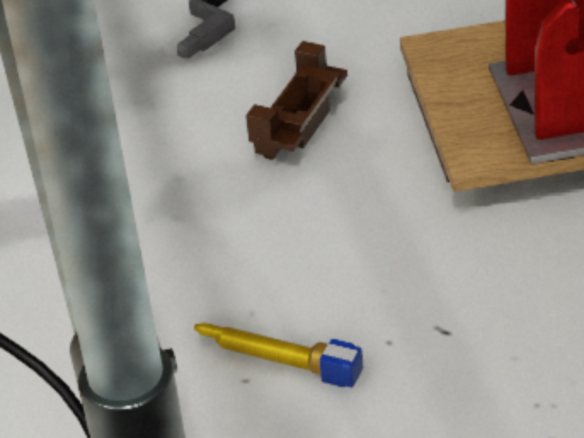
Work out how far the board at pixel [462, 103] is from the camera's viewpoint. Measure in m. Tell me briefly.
The camera is 1.040 m from the board at pixel [462, 103].
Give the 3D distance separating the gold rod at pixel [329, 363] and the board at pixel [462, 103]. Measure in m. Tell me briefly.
0.213 m or so.
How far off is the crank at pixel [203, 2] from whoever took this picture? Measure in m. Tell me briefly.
Estimated at 1.176 m.
